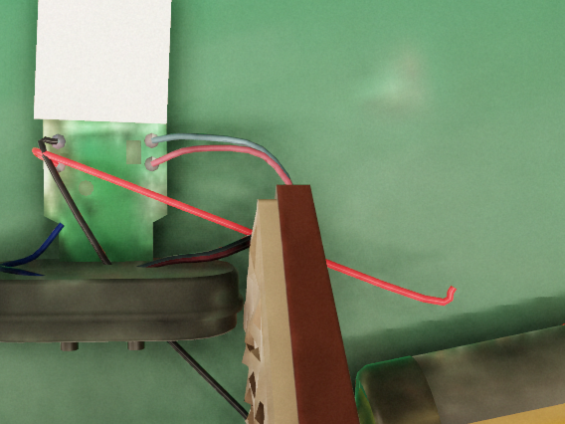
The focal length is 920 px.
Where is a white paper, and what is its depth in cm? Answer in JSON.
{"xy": [108, 57], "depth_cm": 11.6}
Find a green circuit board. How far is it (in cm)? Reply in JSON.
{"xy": [97, 163], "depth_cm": 11.8}
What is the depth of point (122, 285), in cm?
10.2
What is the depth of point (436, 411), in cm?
10.7
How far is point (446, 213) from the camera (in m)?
0.12
